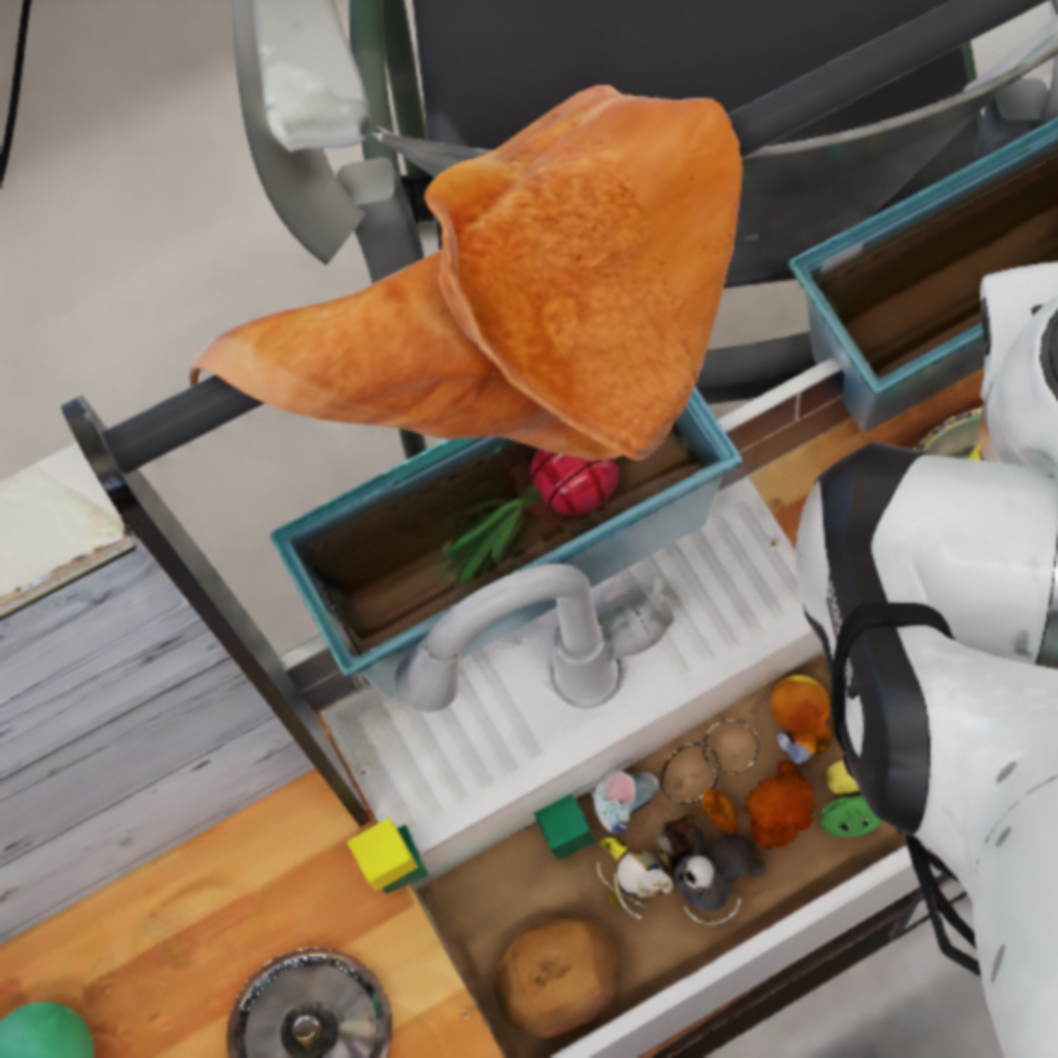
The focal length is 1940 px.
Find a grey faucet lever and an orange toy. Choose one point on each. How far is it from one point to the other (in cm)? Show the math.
Grey faucet lever: pixel (640, 622), depth ≈ 121.4 cm
Orange toy: pixel (801, 694), depth ≈ 131.8 cm
Gap across the image ≈ 11.8 cm
Depth gap = 131.8 − 121.4 = 10.4 cm
Total distance = √(gap across the image² + depth gap²) = √(11.8² + 10.4²) = 15.7 cm
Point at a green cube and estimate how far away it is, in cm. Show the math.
Location: (559, 824)
Edge pixels: (552, 802), (576, 850)
Size in the image = √((576 − 552)² + (850 − 802)²) = 54 px
Physical size ≈ 3.7 cm
Distance from the camera = focal length × physical size / size in the image = 1940 × 3.7 / 54 = 132.9 cm
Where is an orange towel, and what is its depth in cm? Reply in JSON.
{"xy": [607, 208], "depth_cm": 81.1}
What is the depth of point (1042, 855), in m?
0.62
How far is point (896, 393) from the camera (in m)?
1.21
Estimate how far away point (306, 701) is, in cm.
122.0
